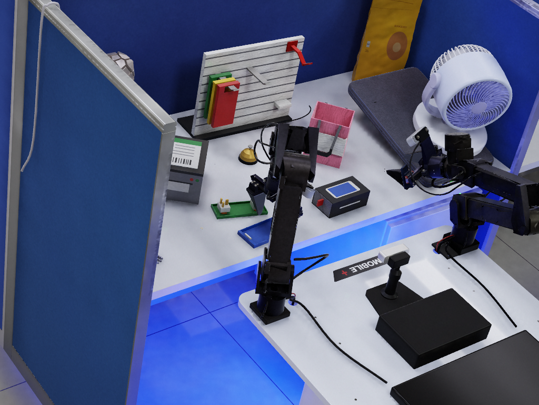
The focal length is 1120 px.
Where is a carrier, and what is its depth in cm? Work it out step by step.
Location: (330, 149)
Edges: (320, 163), (335, 105)
Size in the image = √((335 − 320)² + (163 − 105)²) = 60 px
Real size ≈ 16.2 cm
Distance = focal length × real size ÷ size in the image = 1120 × 16.2 ÷ 60 = 302.4 cm
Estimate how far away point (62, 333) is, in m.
2.92
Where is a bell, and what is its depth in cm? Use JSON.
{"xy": [244, 157], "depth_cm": 298.4}
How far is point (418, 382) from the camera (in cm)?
241.2
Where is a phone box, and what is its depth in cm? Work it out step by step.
Location: (344, 198)
Edges: (335, 181), (346, 212)
Size in the image = √((346 − 335)² + (212 − 181)²) = 33 px
Real size ≈ 8.7 cm
Distance = focal length × real size ÷ size in the image = 1120 × 8.7 ÷ 33 = 295.3 cm
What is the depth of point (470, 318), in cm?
257.4
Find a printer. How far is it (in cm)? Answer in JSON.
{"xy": [180, 179], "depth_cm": 276.9}
